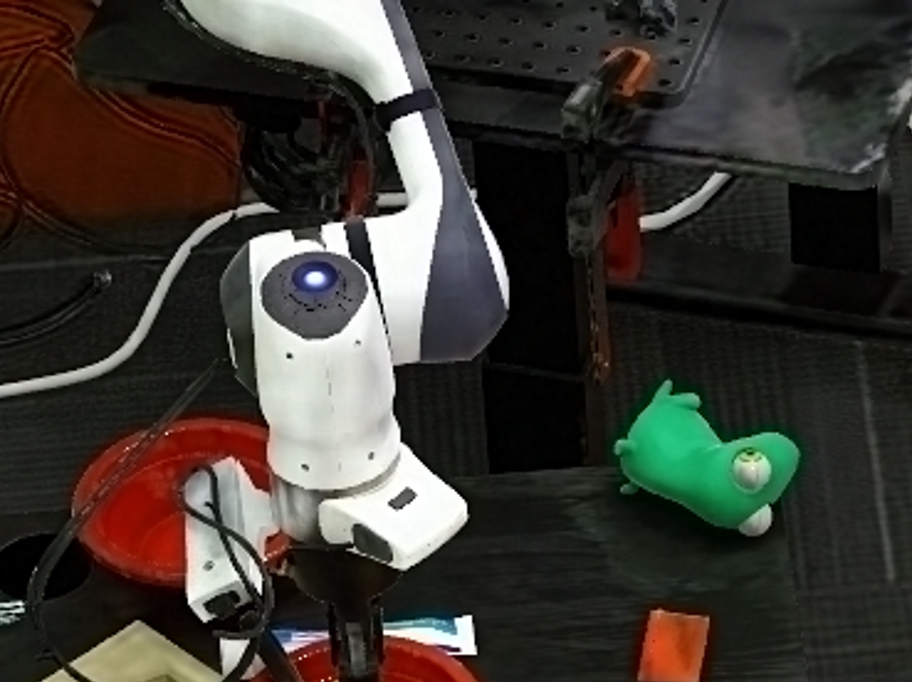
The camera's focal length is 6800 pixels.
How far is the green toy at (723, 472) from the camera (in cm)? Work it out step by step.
Real size ≈ 11.6 cm
Endpoints: (630, 430), (778, 497)
Apparent size = √((778 - 630)² + (497 - 430)²) = 162 px
Depth = focal length × real size / apparent size = 6800 × 11.6 / 162 = 486.9 cm
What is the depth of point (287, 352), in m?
4.261
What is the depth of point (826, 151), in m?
4.793
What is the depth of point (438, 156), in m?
4.374
